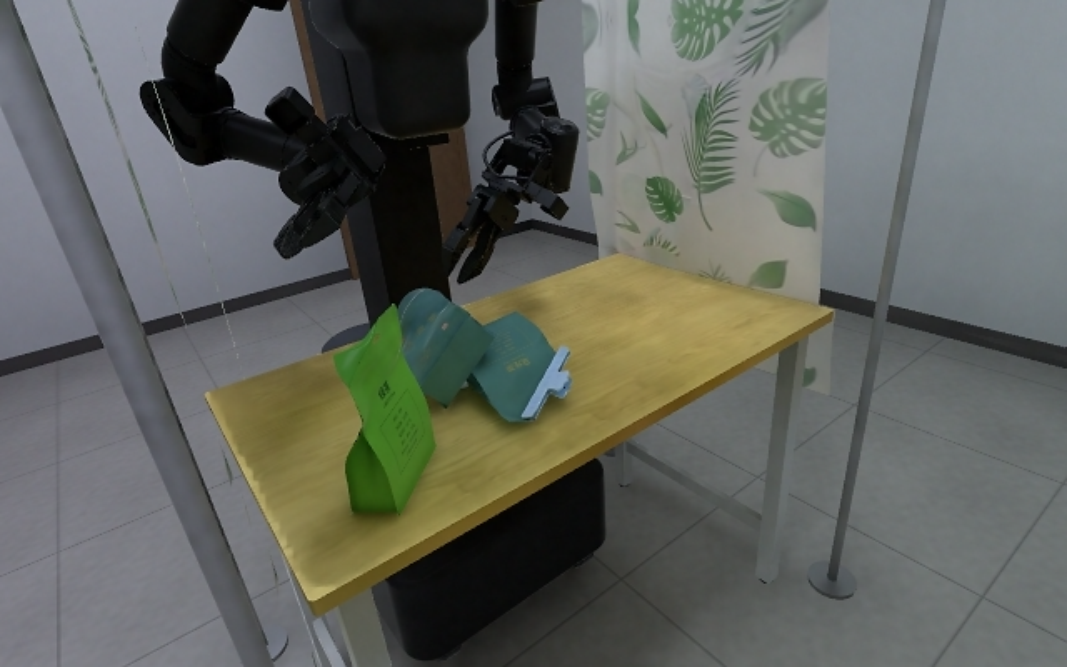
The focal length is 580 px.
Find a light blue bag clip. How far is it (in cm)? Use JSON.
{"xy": [551, 379], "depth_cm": 91.9}
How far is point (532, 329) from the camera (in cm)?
99.9
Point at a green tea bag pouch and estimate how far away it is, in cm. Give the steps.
Pixel: (387, 376)
Edge pixels: (376, 320), (396, 511)
Size in the image = sqrt((396 - 376)^2 + (511 - 320)^2) = 192 px
True size: about 23.5 cm
Depth = focal length * true size / size in the image = 580 * 23.5 / 192 = 71.0 cm
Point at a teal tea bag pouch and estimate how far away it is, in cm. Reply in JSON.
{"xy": [517, 347], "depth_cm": 96.8}
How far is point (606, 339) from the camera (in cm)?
112.6
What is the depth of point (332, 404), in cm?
98.5
